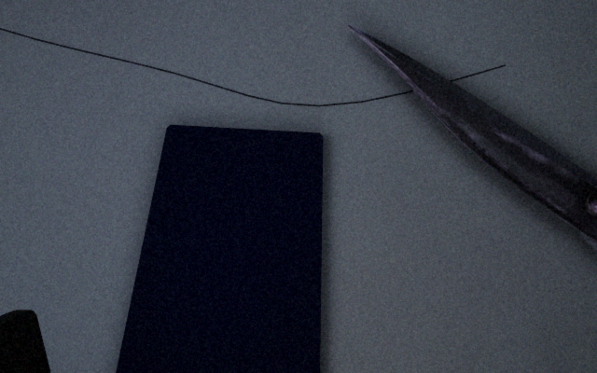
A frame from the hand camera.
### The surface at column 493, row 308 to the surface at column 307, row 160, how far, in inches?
4 in.

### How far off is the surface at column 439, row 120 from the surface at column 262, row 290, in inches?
4 in.

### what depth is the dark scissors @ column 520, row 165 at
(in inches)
9 in.

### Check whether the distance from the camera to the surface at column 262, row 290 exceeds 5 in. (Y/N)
Y.

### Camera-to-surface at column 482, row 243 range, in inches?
9 in.

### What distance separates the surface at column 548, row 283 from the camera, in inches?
9 in.

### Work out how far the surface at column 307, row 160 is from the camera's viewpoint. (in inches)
9 in.

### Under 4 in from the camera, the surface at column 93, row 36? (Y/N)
N.

